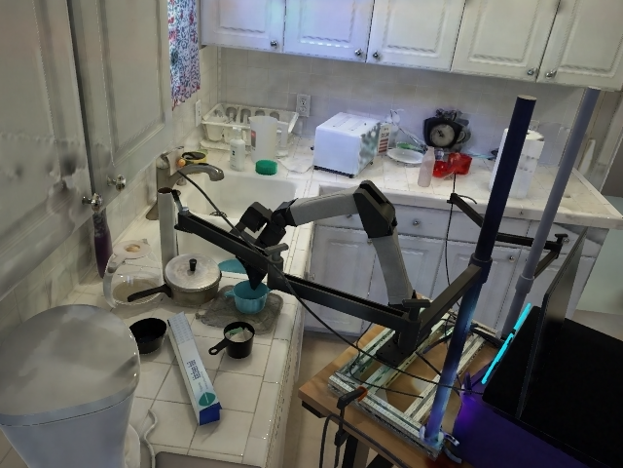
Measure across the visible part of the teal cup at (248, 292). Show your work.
Physical span ≈ 10.3 cm
Edges: (238, 282), (263, 308)
Apparent span = √((263 − 238)² + (308 − 282)²) = 36 px
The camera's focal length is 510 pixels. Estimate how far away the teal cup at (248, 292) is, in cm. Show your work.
Depth = focal length × physical span / apparent span = 510 × 10.3 / 36 = 145.9 cm
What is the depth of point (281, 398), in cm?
131.8
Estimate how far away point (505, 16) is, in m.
2.179
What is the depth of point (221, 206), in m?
2.353
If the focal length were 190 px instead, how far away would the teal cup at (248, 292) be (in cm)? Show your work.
Depth = focal length × physical span / apparent span = 190 × 10.3 / 36 = 54.4 cm
